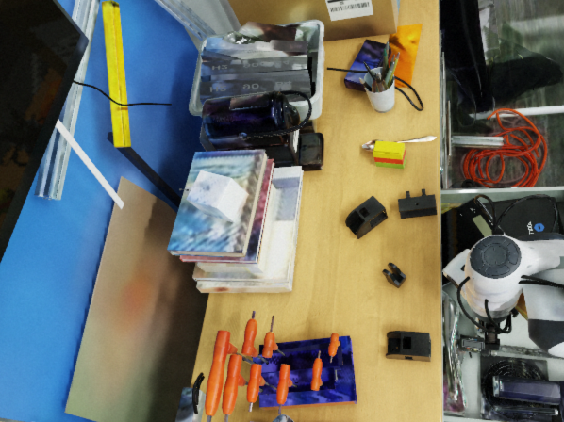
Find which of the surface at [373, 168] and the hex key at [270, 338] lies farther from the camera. the surface at [373, 168]
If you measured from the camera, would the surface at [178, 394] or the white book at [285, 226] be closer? I'd say the white book at [285, 226].
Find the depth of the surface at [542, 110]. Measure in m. Depth: 2.13 m.
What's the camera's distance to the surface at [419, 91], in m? Looks like 1.24 m.
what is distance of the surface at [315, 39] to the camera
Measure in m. Roughly 1.31 m.
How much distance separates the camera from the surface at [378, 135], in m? I'd say 1.22 m.
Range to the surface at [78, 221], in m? Around 1.21 m.
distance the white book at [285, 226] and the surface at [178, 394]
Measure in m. My estimate is 0.73 m.
